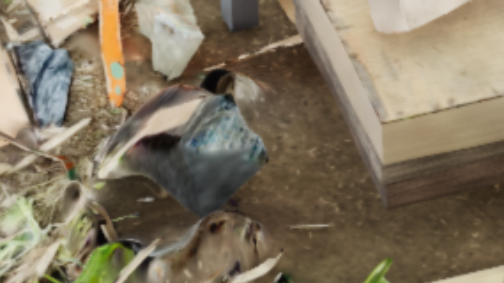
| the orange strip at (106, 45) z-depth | 3.5 m |
